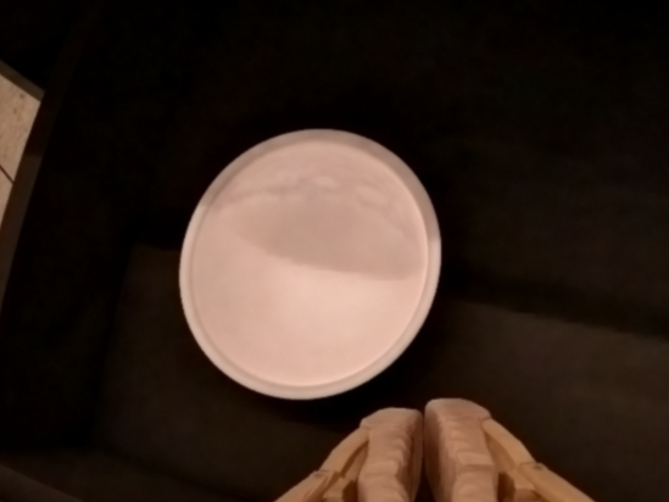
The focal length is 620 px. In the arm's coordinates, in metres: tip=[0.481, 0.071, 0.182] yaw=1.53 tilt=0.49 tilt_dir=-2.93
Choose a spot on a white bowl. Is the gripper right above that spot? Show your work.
White bowl: at (282, 291)
Going straight down, the gripper lands at: (454, 417)
Error right in the picture ≈ -0.092 m
Error up in the picture ≈ 0.067 m
Picture right, in the arm's axes = (cos(yaw), sin(yaw)) = (cos(1.53), sin(1.53)) = (0.041, 0.999)
Picture up, in the arm's axes = (-sin(yaw), cos(yaw)) = (-0.999, 0.041)
Move = error right * picture right + error up * picture up = -0.092 * (0.041, 0.999) + 0.067 * (-0.999, 0.041) = (-0.071, -0.089) m
New position = tip + move = (0.481, 0.071) + (-0.071, -0.089) = (0.410, -0.018) m
Distance to move = sqrt((-0.071)^2 + (-0.089)^2) = 0.114 m
Lined up (within 0.02 m)? 0.114 >= 0.02, so no
